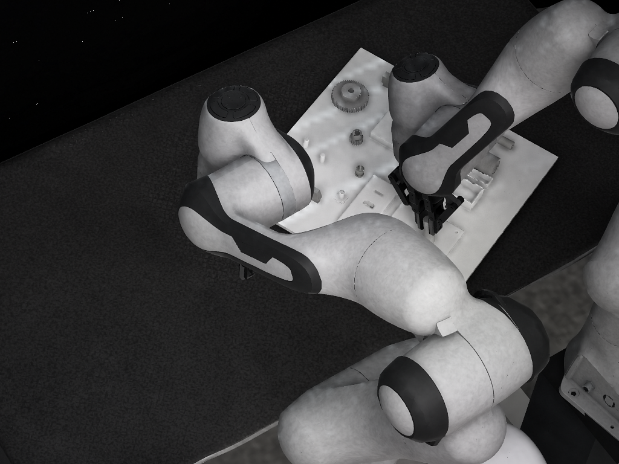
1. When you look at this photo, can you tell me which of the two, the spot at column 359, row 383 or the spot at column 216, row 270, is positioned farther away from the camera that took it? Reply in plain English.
The spot at column 216, row 270 is the farther one.
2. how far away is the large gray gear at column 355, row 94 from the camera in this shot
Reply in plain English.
I'd say 359cm.
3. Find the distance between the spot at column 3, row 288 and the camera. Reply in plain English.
Roughly 335cm from the viewpoint.
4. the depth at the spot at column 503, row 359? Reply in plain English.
Somewhere near 254cm.
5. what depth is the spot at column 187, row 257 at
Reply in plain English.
The camera is 341cm from the spot at column 187, row 257.
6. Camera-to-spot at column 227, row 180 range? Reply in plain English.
It's roughly 274cm from the lens.
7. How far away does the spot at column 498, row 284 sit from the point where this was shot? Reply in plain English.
About 344cm.
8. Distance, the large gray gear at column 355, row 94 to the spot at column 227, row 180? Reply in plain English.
88cm or so.
